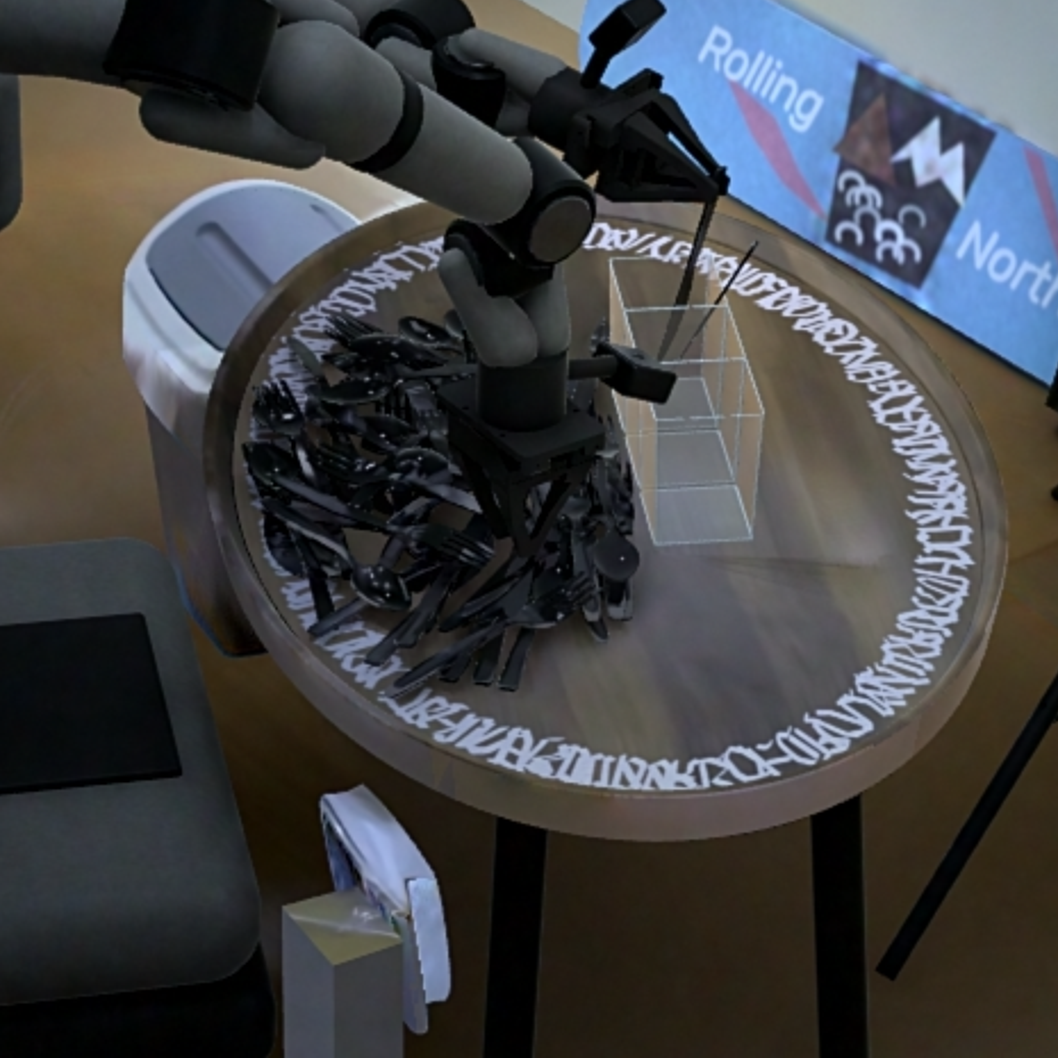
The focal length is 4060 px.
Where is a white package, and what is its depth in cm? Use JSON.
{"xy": [367, 842], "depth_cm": 251.5}
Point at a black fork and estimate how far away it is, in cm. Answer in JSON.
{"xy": [428, 667], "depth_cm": 259.6}
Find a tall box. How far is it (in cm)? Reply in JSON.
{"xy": [326, 1018], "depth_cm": 246.3}
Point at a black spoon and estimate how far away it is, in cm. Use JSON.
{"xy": [617, 560], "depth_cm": 269.3}
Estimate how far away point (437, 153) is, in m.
2.36
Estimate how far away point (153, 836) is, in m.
2.72
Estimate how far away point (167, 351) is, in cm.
313.9
